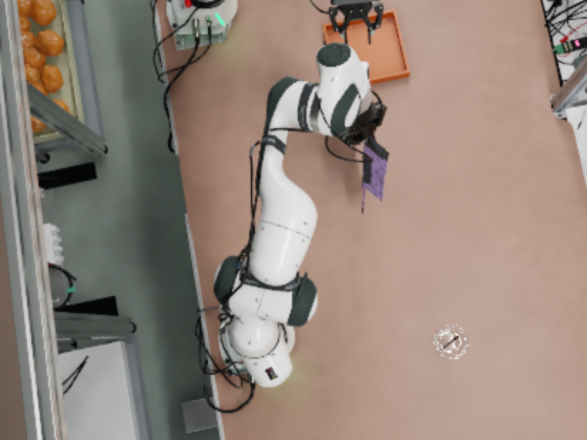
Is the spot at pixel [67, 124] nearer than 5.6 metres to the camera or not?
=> Yes.
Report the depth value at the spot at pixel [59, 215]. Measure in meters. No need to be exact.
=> 3.0
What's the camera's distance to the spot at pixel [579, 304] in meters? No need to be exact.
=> 2.0
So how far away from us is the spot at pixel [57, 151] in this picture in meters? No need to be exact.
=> 3.1
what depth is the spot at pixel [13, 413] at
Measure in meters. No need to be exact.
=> 2.0
